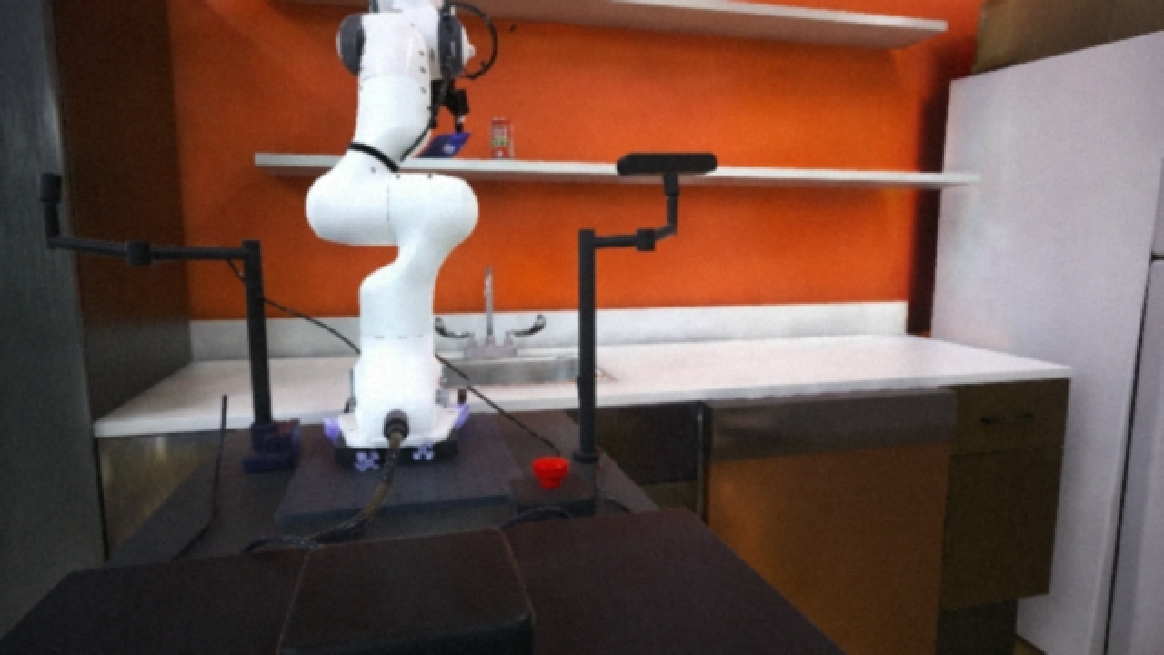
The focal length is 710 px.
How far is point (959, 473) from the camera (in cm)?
171.9
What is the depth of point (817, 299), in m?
2.262
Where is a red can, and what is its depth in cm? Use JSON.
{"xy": [497, 133], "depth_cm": 177.3}
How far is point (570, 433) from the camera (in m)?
1.219
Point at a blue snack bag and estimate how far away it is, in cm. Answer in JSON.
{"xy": [448, 150], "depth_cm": 174.2}
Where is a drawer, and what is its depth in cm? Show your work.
Location: (993, 421)
Opposite edges: (1004, 382), (1010, 451)
Apparent span = √((1010 − 1004)² + (451 − 382)²) = 69 px
Actual span ≈ 17.8 cm
Distance = focal length × actual span ÷ apparent span = 710 × 17.8 ÷ 69 = 183.2 cm
